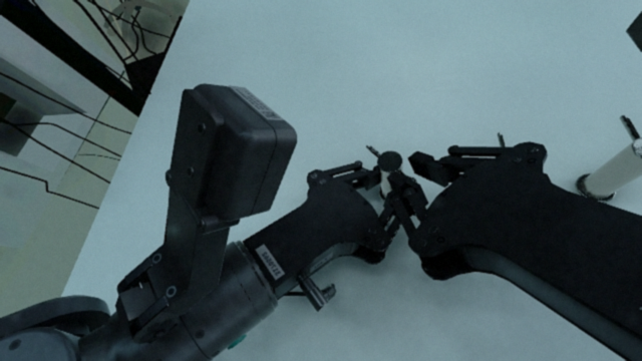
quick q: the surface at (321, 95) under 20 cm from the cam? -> no
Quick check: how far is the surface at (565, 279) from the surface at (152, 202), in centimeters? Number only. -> 38.8
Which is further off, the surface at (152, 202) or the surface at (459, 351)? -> surface at (152, 202)
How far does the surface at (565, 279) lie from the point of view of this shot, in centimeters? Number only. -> 10.4
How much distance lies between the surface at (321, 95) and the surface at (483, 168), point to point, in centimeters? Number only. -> 23.8
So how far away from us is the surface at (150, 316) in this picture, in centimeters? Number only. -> 13.1
